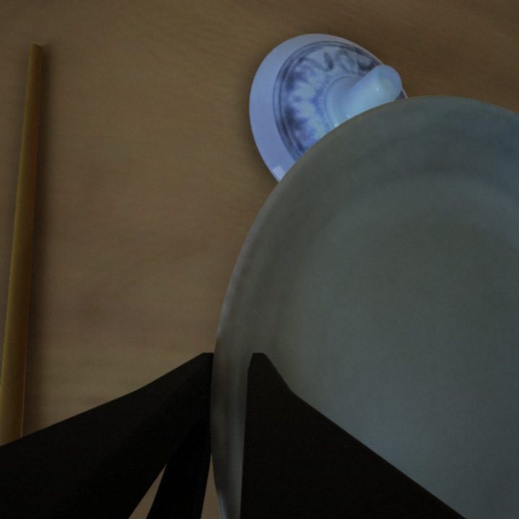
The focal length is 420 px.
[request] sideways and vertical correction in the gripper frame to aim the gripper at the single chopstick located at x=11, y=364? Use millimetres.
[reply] You'd move 74mm to the left and 15mm down.
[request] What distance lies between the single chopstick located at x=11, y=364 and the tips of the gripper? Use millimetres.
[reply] Around 80mm to the single chopstick located at x=11, y=364.
